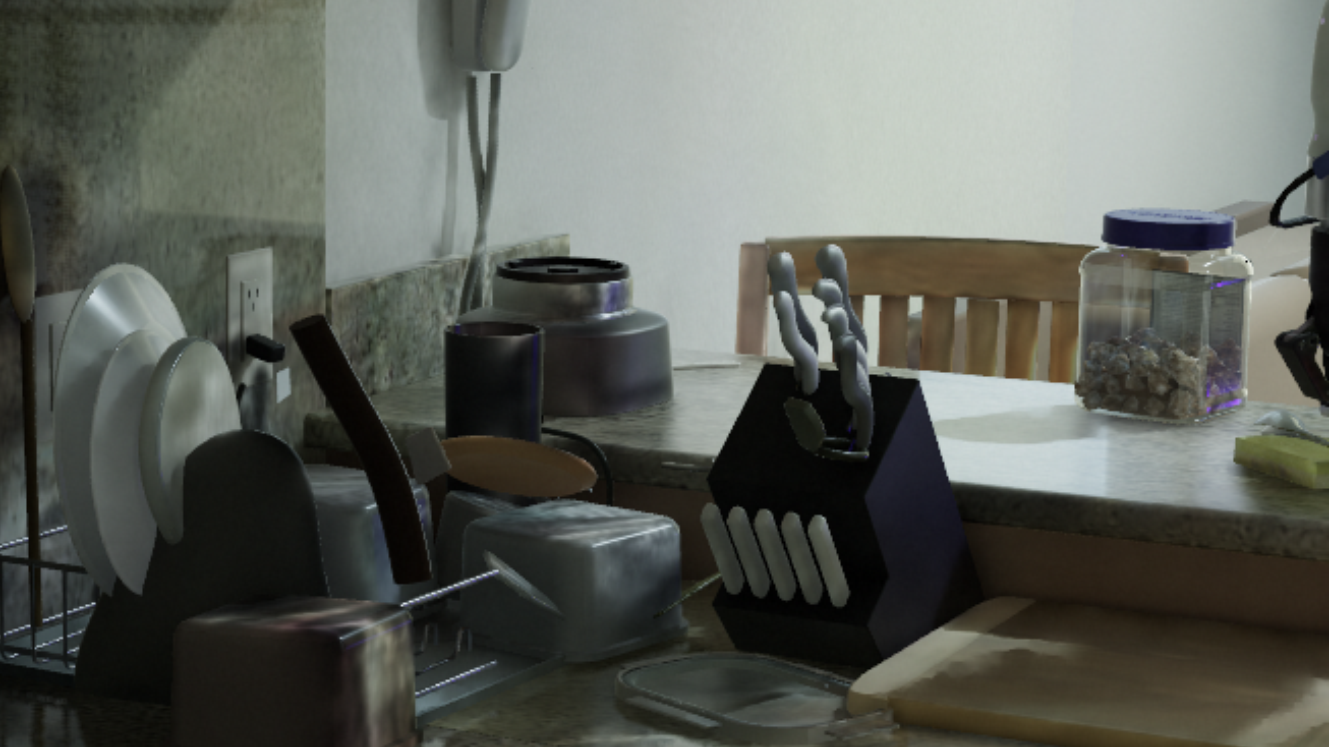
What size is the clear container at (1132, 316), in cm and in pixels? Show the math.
Actual size ≈ 14.7 cm
Edge pixels: (1158, 421), (1167, 250)
Size in pixels = √((1167 - 1158)² + (421 - 250)²) = 171 px
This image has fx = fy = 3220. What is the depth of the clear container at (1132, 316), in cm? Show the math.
Depth = focal length × actual size / size in pixels = 3220 × 14.7 / 171 = 276.8 cm
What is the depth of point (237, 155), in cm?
263.6
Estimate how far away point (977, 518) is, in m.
2.498
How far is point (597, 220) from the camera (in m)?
3.288
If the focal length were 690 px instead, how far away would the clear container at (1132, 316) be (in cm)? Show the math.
Depth = focal length × actual size / size in pixels = 690 × 14.7 / 171 = 59.3 cm
